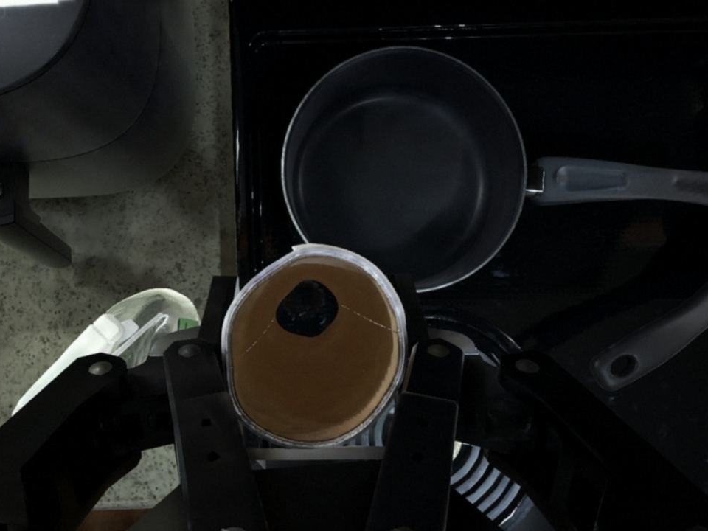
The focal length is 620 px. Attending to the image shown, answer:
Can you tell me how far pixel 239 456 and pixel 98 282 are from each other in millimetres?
558

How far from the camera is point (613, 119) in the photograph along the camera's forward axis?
1.994 feet

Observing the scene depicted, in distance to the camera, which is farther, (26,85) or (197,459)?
(26,85)

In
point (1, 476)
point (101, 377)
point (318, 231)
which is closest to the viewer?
point (1, 476)

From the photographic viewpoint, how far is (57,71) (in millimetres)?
347

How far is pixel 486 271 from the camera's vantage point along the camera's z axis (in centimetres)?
59.1

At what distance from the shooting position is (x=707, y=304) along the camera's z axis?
0.519 metres

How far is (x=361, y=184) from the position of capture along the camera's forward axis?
1.866 feet

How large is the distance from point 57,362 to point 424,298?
33.8 centimetres

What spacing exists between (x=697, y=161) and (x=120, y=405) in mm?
621

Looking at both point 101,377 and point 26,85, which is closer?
point 101,377

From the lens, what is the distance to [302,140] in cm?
55.3

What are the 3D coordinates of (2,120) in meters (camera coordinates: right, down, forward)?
(-0.217, -0.090, 0.371)

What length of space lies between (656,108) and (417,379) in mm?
575

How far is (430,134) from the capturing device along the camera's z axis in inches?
22.68

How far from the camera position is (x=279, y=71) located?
0.582 meters

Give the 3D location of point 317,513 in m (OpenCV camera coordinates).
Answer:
(-0.006, 0.042, 0.105)
